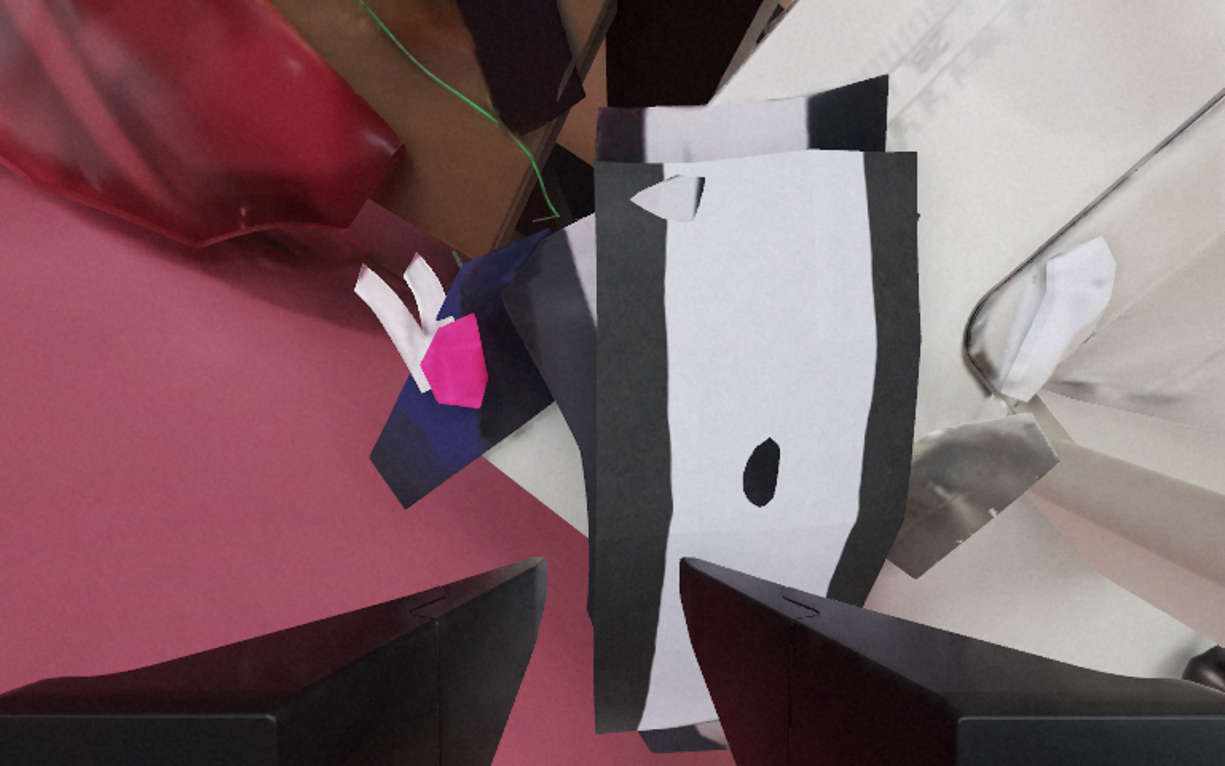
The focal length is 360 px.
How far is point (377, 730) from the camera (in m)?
0.036
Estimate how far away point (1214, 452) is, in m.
0.093
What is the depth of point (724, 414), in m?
0.101
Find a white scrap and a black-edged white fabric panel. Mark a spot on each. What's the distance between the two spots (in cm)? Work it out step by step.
White scrap: pixel (1074, 323), depth ≈ 11.6 cm
Black-edged white fabric panel: pixel (712, 321), depth ≈ 10.0 cm
Gap across the image ≈ 12.2 cm
Depth gap = 11.6 - 10.0 = 1.6 cm
Total distance = sqrt(gap across the image^2 + depth gap^2) = sqrt(12.2^2 + 1.6^2) = 12.3 cm
